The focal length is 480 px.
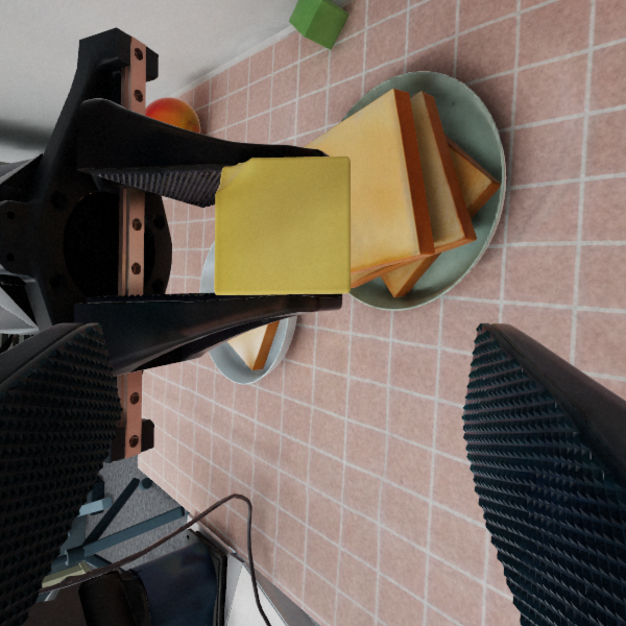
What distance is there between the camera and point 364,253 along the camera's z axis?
1.101ft

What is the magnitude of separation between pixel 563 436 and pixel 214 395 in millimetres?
590

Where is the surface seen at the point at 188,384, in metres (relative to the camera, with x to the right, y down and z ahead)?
(-0.171, 0.095, 0.669)

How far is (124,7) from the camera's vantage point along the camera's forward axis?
0.47m

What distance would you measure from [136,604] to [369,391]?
34.3 cm

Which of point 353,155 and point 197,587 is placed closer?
point 353,155

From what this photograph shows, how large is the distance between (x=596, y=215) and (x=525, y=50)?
0.12 m

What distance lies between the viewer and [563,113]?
0.29 m

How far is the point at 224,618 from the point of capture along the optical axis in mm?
584

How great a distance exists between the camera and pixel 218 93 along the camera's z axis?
0.60 meters

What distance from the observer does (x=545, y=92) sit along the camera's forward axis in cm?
29.7

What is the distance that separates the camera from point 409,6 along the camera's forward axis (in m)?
0.37

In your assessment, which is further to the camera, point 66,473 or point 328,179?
point 328,179

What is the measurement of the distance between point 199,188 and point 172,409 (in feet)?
1.98

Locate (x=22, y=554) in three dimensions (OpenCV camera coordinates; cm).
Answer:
(-3.7, 3.0, 6.4)

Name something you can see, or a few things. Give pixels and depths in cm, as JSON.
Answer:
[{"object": "yellow block", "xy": [291, 216], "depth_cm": 11.8}, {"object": "green cube block", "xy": [318, 20], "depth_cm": 41.3}]

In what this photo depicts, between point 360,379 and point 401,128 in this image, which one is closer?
point 401,128

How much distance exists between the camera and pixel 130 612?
51.6 cm
